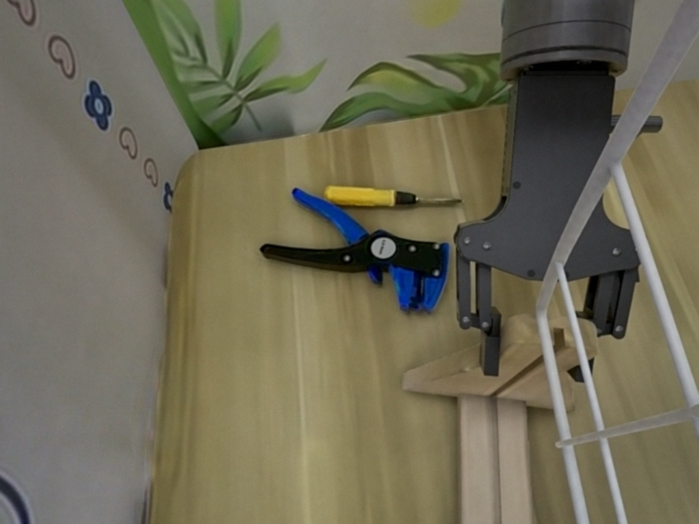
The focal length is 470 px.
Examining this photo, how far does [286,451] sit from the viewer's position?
381mm

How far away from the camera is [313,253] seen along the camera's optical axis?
433mm

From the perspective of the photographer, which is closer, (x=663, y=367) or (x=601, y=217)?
(x=601, y=217)

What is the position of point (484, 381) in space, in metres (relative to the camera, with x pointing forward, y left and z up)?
(0.309, -0.089, -0.078)

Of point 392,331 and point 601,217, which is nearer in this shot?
point 601,217

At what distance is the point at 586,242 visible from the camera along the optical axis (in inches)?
8.82

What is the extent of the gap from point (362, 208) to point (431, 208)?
2.68 inches

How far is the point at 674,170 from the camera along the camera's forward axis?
452 millimetres

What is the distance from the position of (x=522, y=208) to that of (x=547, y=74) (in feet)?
0.204

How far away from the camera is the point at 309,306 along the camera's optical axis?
0.432 m

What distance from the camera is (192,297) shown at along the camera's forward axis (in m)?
0.447

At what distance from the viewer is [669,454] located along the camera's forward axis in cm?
35.3

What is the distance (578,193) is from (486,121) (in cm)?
30.4

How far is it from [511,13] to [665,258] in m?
0.308

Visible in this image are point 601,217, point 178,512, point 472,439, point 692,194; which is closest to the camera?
point 601,217

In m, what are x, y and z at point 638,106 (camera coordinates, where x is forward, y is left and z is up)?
(0.077, -0.047, 0.026)

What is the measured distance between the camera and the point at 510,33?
8.57 inches

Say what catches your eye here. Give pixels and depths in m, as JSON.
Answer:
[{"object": "white wire grid panel", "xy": [667, 53], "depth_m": 0.067}, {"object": "yellow handled screwdriver", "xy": [338, 192], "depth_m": 0.459}]
